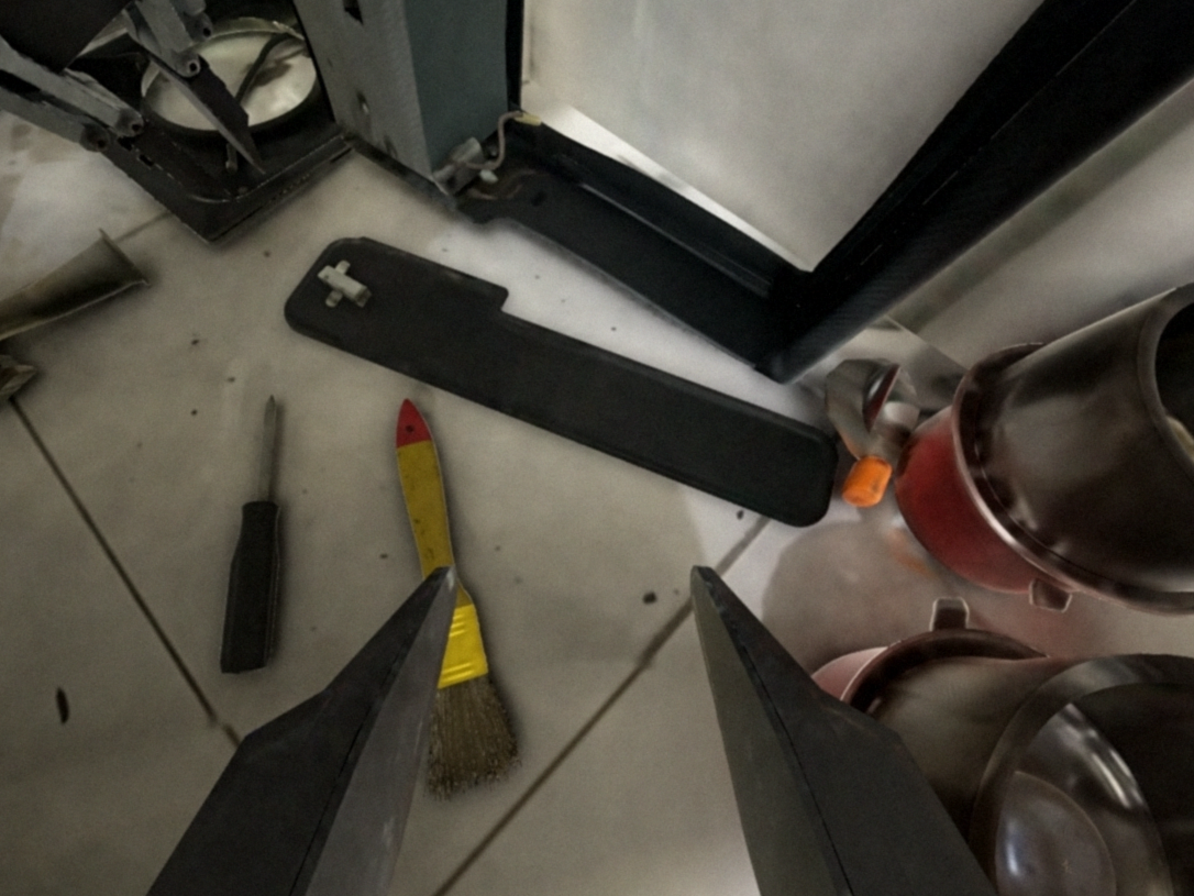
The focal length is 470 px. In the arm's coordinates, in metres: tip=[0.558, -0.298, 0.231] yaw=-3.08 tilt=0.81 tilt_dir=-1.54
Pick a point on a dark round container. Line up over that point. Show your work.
Dark round container: pixel (1118, 443)
Going straight down, the gripper lands at: (562, 597)
Gap right in the picture ≈ 0.191 m
Gap up in the picture ≈ 0.049 m
Picture right, in the arm's axes = (cos(yaw), sin(yaw)) = (cos(-3.08), sin(-3.08)) = (-0.998, -0.062)
Picture up, in the arm's axes = (-sin(yaw), cos(yaw)) = (0.062, -0.998)
Move = gap right * picture right + gap up * picture up = 0.191 * (-0.998, -0.062) + 0.049 * (0.062, -0.998) = (-0.188, -0.061) m
Goal = tip + move = (0.558, -0.298) + (-0.188, -0.061) = (0.370, -0.359) m
Distance to move = sqrt((-0.188)^2 + (-0.061)^2) = 0.198 m
Lined up before moving (within 0.02 m)? 0.198 >= 0.02, so no
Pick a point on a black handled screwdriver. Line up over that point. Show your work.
Black handled screwdriver: pixel (258, 545)
Going straight down, the gripper lands at: (562, 597)
Gap right in the picture ≈ -0.148 m
Gap up in the picture ≈ 0.023 m
Picture right, in the arm's axes = (cos(yaw), sin(yaw)) = (cos(-3.08), sin(-3.08)) = (-0.998, -0.062)
Picture up, in the arm's axes = (-sin(yaw), cos(yaw)) = (0.062, -0.998)
Move = gap right * picture right + gap up * picture up = -0.148 * (-0.998, -0.062) + 0.023 * (0.062, -0.998) = (0.149, -0.014) m
Goal = tip + move = (0.558, -0.298) + (0.149, -0.014) = (0.707, -0.312) m
Distance to move = sqrt(0.149^2 + (-0.014)^2) = 0.150 m
Lined up before moving (within 0.02 m)? 0.150 >= 0.02, so no
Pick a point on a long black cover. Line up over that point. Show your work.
Long black cover: pixel (499, 367)
Going straight down, the gripper lands at: (562, 597)
Gap right in the picture ≈ -0.038 m
Gap up in the picture ≈ 0.129 m
Picture right, in the arm's axes = (cos(yaw), sin(yaw)) = (cos(-3.08), sin(-3.08)) = (-0.998, -0.062)
Picture up, in the arm's axes = (-sin(yaw), cos(yaw)) = (0.062, -0.998)
Move = gap right * picture right + gap up * picture up = -0.038 * (-0.998, -0.062) + 0.129 * (0.062, -0.998) = (0.046, -0.126) m
Goal = tip + move = (0.558, -0.298) + (0.046, -0.126) = (0.604, -0.424) m
Distance to move = sqrt(0.046^2 + (-0.126)^2) = 0.134 m
Lined up before moving (within 0.02 m)? 0.134 >= 0.02, so no
